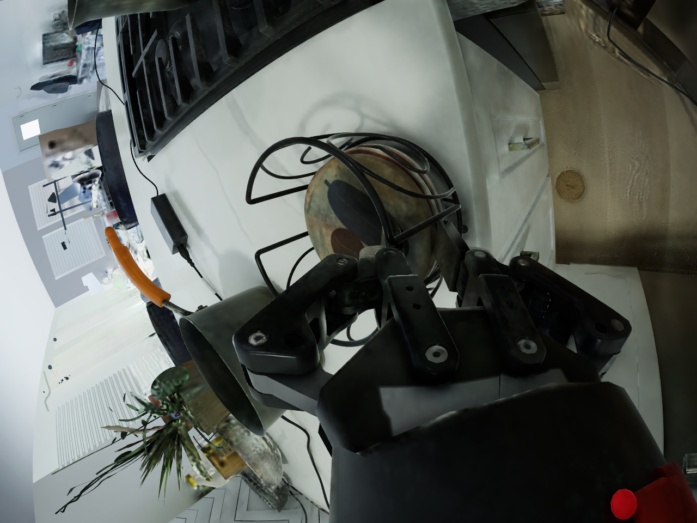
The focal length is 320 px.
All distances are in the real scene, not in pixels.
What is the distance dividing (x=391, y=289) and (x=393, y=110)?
0.14 metres

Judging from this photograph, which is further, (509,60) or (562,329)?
(509,60)

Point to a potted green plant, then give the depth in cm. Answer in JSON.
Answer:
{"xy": [185, 389], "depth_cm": 61.4}

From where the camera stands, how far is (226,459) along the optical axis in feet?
2.17

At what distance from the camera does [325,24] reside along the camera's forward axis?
0.605 feet

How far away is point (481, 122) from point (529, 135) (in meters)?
0.34

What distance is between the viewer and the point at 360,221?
0.20 m

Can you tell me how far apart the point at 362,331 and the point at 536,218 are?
1.375 feet

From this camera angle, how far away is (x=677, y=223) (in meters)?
0.60

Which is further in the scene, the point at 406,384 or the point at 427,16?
the point at 427,16

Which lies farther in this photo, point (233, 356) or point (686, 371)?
point (686, 371)

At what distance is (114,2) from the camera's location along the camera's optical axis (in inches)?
5.71

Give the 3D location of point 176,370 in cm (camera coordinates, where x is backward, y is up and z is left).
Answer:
(-58.0, -23.3, 36.8)

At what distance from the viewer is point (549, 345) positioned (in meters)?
0.08

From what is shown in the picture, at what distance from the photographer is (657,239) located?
66.5 centimetres

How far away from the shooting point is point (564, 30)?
61.2cm

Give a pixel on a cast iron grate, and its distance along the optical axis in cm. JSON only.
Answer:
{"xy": [266, 10], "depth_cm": 18.4}

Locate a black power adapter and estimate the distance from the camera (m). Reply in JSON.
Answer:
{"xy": [169, 217], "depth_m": 0.507}

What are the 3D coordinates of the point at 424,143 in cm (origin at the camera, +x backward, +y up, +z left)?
(-18.6, 7.5, -4.8)

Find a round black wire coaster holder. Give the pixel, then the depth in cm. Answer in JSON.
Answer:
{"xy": [386, 226], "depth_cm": 12.8}

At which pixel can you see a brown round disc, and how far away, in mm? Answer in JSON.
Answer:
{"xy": [572, 183], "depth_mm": 805}

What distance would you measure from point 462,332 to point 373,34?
0.19 metres
